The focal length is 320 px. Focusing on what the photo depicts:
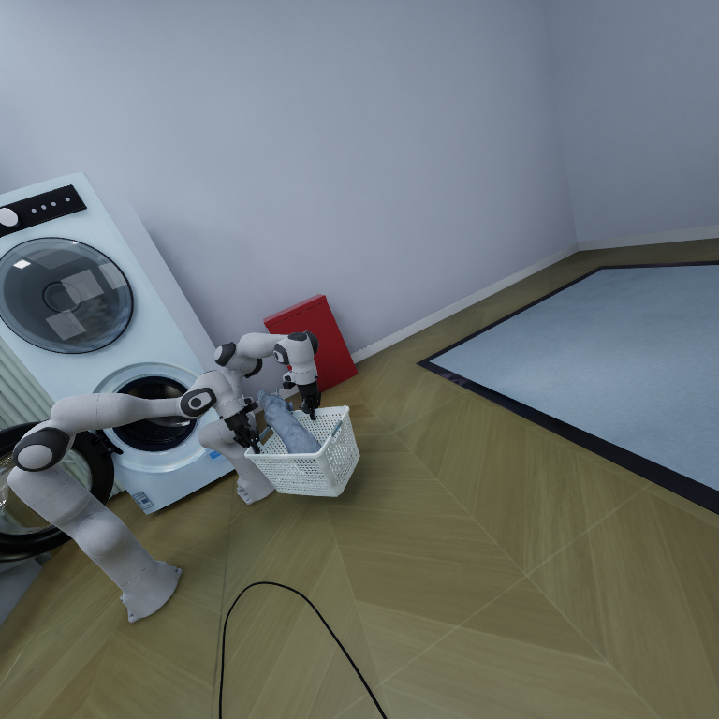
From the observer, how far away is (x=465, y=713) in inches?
23.56

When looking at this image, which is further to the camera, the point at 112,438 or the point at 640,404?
the point at 112,438

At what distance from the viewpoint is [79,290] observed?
1274 mm

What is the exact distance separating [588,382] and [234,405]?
1.359m

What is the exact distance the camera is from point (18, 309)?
123.4cm

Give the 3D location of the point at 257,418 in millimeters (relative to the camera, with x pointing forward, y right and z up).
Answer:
(2256, -711, -416)

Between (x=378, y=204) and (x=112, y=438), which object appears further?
(x=378, y=204)

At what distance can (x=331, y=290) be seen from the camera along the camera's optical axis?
2336mm

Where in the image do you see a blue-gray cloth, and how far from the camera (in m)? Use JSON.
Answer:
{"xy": [283, 423], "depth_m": 1.172}

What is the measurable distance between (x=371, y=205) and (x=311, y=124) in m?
0.608

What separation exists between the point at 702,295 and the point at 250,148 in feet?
8.341

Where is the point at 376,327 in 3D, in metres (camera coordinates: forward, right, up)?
(2.504, 0.135, 0.251)

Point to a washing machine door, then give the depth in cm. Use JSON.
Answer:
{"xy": [64, 293], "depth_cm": 126.0}

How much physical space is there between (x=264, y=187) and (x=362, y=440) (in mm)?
1694

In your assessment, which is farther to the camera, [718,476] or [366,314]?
[366,314]

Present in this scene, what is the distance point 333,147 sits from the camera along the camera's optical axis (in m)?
2.128

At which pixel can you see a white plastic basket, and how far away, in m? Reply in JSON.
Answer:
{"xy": [321, 457], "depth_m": 1.003}

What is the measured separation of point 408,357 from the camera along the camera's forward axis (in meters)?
2.218

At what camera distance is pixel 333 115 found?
208.6 cm

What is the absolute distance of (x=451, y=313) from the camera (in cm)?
266.2
